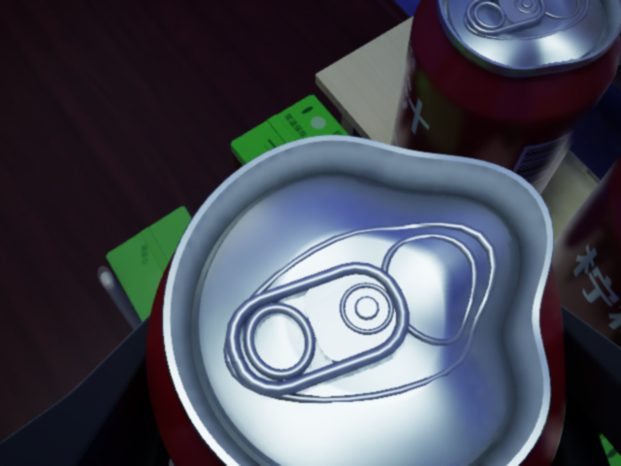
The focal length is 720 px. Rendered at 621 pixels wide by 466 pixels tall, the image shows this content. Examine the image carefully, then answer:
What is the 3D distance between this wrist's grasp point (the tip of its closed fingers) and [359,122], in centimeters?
21.0

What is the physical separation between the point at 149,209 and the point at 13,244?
84 mm

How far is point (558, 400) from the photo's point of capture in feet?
0.338

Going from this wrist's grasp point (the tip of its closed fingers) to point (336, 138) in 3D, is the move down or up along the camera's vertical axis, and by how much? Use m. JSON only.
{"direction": "up", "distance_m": 0.032}

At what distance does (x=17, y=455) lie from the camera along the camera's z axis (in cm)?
8.4

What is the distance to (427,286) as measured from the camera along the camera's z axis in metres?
0.099

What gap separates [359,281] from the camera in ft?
0.321

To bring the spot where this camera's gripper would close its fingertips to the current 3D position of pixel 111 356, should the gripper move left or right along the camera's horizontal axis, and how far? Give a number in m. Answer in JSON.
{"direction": "left", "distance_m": 0.038}

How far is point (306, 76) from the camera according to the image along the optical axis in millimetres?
481

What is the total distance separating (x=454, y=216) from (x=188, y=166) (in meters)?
0.365

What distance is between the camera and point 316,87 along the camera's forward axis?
477 millimetres

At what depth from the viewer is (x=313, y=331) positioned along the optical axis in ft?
0.312

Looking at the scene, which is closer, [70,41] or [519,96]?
[519,96]

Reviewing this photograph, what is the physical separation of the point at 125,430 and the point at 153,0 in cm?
45.9

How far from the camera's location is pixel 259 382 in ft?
0.300

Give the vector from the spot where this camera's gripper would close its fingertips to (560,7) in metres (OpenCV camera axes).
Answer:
(0.068, -0.087, 0.084)

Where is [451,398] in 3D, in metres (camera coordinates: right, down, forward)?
(0.018, 0.022, 0.093)

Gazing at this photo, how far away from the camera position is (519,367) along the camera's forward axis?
9.8cm

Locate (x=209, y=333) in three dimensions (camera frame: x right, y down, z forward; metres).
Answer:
(-0.014, 0.014, 0.097)

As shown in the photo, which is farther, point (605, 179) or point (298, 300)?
point (605, 179)

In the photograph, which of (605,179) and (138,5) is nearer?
(605,179)

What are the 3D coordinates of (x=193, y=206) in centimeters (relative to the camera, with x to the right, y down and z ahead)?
(-7.2, -1.6, 44.2)

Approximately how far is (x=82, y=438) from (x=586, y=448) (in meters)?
0.079

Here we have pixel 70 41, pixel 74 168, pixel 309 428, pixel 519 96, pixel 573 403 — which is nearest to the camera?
pixel 309 428

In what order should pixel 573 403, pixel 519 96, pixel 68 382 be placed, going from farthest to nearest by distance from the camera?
pixel 68 382 → pixel 519 96 → pixel 573 403

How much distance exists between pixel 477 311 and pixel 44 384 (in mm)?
352

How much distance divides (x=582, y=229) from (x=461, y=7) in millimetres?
79
